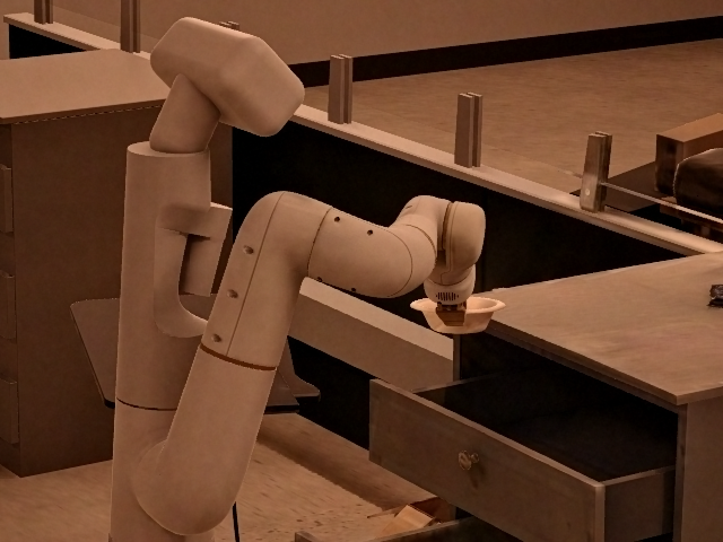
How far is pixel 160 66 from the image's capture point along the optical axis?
3.65m

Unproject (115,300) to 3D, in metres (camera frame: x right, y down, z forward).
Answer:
(-0.482, 0.059, 5.057)

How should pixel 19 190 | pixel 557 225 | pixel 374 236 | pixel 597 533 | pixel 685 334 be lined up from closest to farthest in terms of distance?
pixel 374 236 < pixel 597 533 < pixel 685 334 < pixel 557 225 < pixel 19 190

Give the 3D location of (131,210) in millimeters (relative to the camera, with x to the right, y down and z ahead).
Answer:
(-322, -85, 3610)

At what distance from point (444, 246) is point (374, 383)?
1.629 ft

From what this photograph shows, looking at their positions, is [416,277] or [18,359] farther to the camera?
[18,359]

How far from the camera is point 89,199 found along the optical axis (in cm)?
586.6

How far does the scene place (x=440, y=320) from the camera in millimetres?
4096

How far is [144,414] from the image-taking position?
3657 mm

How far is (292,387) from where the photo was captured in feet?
14.89

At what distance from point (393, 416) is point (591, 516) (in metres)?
0.52

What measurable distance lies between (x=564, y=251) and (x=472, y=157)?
0.38m

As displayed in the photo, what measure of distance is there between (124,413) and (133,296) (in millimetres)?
175

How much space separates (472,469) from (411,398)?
7.40 inches

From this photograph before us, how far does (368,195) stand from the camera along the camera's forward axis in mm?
5771

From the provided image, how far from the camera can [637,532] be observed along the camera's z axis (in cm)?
391.8

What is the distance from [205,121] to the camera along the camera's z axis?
3.60 metres

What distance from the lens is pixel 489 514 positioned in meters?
4.05

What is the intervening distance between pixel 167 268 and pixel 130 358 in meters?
0.14

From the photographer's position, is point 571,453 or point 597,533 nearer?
point 597,533

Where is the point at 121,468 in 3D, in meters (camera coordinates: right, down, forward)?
(-0.345, 0.283, 3.700)

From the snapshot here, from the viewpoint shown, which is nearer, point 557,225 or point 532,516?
point 532,516

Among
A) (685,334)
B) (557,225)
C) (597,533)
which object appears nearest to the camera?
(597,533)
